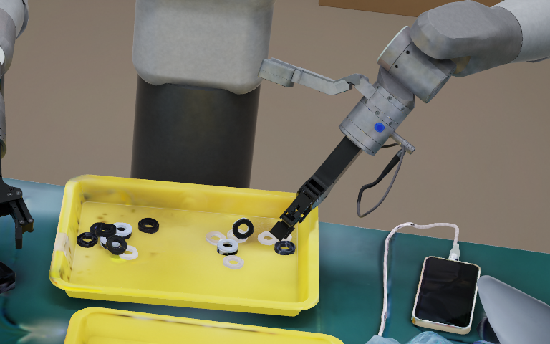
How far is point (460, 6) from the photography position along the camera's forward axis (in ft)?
8.016

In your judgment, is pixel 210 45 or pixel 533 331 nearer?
pixel 533 331

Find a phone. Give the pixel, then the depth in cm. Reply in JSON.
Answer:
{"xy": [442, 306], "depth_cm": 251.2}

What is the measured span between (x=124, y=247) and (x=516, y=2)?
588 millimetres

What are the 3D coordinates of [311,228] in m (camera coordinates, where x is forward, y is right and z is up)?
(2.598, 0.047, -0.073)

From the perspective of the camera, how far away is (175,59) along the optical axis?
2648mm

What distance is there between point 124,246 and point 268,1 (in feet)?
1.209

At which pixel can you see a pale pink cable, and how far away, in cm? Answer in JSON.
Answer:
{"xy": [391, 234], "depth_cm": 264.6}

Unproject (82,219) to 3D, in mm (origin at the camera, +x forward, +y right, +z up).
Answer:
(2612, -251, -62)

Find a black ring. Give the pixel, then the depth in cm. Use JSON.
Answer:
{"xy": [289, 251], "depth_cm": 258.6}

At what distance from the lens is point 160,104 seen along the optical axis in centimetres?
269.6

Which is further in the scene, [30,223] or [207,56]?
[207,56]

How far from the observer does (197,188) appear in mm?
2651

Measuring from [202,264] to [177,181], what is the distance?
0.729ft

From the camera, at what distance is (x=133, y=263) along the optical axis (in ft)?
8.336

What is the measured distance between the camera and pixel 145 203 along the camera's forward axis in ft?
8.702

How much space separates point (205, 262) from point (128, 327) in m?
0.192

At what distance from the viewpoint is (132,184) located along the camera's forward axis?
2648mm

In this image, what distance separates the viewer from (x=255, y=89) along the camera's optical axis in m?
2.721
